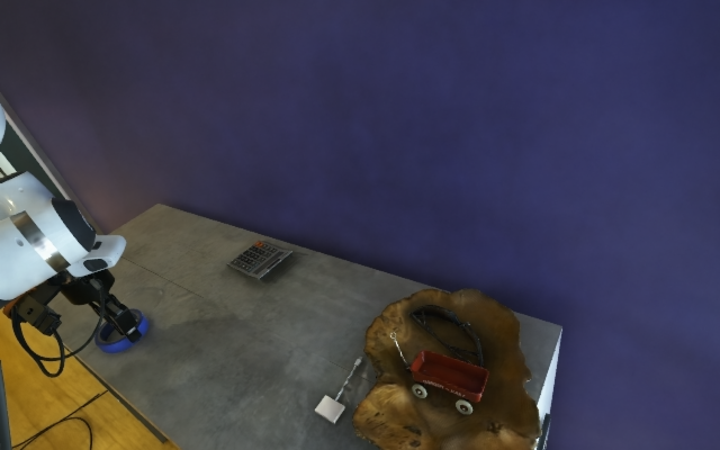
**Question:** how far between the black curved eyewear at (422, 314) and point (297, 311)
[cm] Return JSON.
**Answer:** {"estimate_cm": 25.9}

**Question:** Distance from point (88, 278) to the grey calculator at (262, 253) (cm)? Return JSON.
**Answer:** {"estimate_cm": 34.2}

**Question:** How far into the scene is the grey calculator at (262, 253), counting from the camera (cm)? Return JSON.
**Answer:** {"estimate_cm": 91.5}

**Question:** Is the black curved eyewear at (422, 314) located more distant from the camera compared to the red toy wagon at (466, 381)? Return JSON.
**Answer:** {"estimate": true}

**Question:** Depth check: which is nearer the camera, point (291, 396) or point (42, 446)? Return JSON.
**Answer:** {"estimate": "point (291, 396)"}

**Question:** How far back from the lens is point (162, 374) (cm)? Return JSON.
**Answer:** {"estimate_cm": 70.3}

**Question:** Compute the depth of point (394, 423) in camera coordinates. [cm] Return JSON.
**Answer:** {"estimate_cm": 51.6}

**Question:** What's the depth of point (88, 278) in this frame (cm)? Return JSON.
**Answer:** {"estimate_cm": 66.7}

